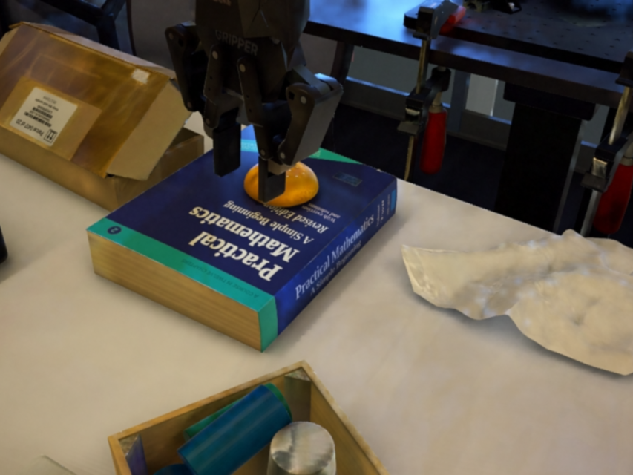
From the blue cylinder at (248, 432), how far is the brown cardboard box at (31, 93), in m? A rough figure will do. Leave out the unit.
=> 0.53
From the spot at pixel (223, 413), how far is the white wipe at (531, 291), in m? A rough figure will do. Leave out the unit.
=> 0.29
From the spot at pixel (550, 4), how far is the spot at pixel (329, 31), in m? A rough figure will do. Leave out the unit.
=> 0.26
From the spot at pixel (469, 182), how far is the spot at pixel (66, 21), in m? A rough figure will do. Leave out the unit.
=> 1.28
From the spot at pixel (350, 410), how far is the spot at pixel (289, 136), in m? A rough figure will do. Leave out the unit.
=> 0.21
